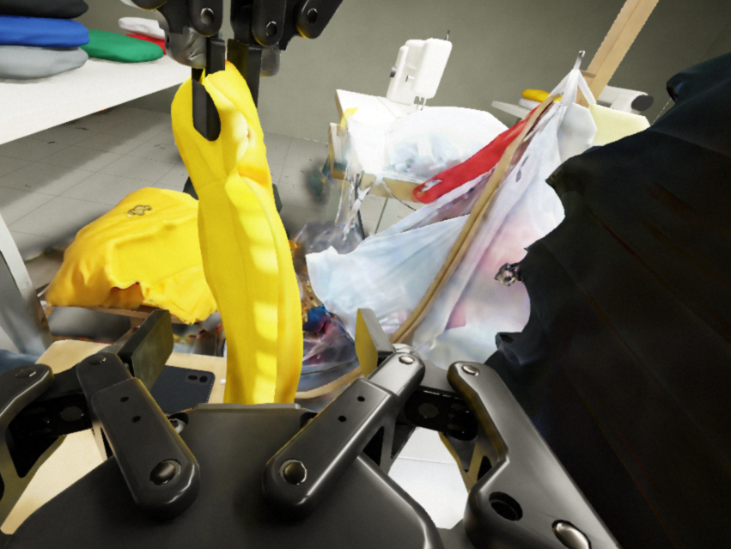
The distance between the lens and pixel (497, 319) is 58.7 centimeters.
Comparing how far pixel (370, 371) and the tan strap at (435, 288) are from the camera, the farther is the tan strap at (435, 288).
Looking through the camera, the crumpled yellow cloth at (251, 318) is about 13.5 centimeters away.
